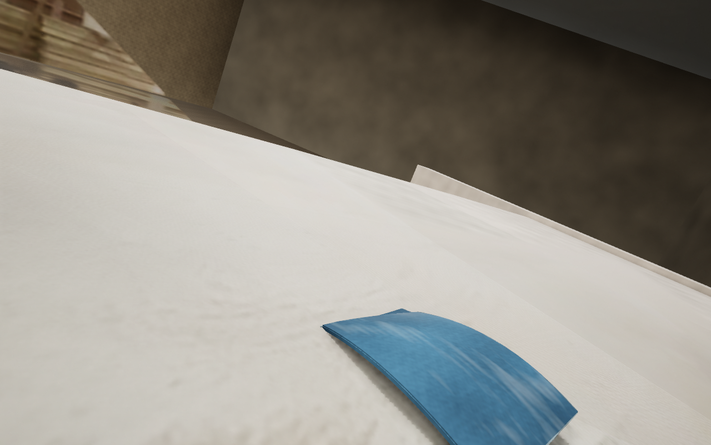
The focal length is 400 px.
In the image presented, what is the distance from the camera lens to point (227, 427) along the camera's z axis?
8.7 cm

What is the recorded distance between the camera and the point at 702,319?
534mm

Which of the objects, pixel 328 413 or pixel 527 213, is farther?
pixel 527 213

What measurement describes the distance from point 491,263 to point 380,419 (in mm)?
280

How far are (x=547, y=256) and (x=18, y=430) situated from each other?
1.909 ft

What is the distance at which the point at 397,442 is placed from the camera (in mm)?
102

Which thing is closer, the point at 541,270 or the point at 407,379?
the point at 407,379

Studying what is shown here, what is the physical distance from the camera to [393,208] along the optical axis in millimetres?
453

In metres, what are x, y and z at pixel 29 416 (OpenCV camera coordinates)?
(-0.060, 0.036, 0.074)

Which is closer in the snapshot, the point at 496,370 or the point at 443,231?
the point at 496,370

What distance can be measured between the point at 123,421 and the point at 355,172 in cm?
59.6

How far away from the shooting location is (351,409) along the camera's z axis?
108mm

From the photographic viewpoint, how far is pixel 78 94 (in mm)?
402

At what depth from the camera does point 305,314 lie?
0.148 m

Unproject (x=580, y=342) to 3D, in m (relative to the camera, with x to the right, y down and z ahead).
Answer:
(0.135, 0.072, 0.240)

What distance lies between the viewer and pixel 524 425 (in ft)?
0.379
